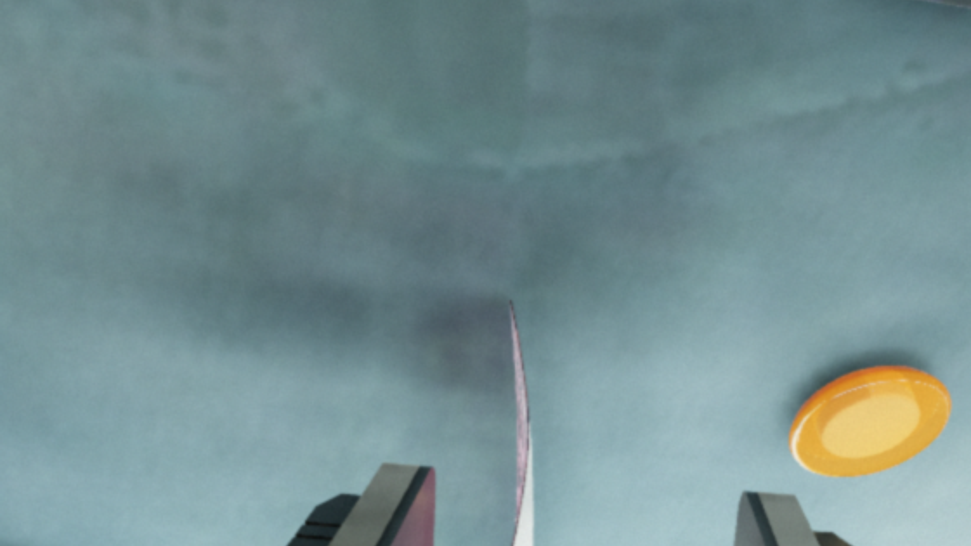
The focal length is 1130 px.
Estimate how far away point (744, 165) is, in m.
0.164
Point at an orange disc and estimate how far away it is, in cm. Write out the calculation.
Location: (890, 427)
Opposite edges: (794, 458), (942, 384)
Size in the image = sqrt((942 - 794)^2 + (458 - 384)^2) = 165 px
Real size: about 2.9 cm
Distance from the camera = focal length * real size / size in the image = 1130 * 2.9 / 165 = 19.9 cm
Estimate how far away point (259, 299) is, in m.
0.172
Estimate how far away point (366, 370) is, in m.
0.187
